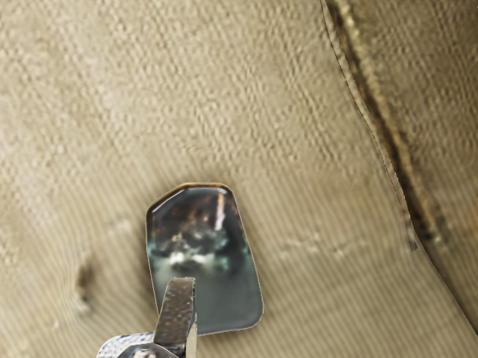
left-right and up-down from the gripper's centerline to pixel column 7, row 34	Left by 0.135 metres and up by 0.074 metres
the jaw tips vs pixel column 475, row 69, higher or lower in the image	Lower
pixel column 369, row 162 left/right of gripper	Right
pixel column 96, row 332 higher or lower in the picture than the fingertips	Lower
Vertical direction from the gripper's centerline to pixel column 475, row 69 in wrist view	Up
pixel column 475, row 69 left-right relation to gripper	Right
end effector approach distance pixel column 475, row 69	0.134 metres
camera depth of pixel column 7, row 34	0.257 metres
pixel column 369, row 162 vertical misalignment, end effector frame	Up by 0.009 metres
